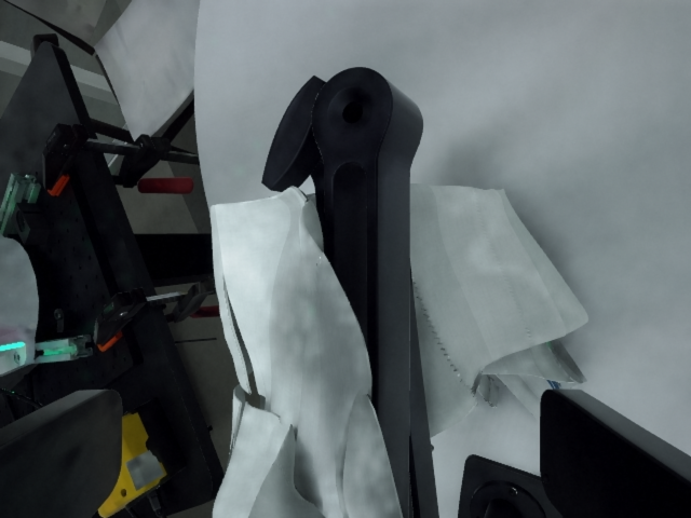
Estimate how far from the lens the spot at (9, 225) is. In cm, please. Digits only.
51.9
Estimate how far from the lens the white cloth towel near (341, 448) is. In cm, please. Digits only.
6.8
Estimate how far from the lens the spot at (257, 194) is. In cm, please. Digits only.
45.3
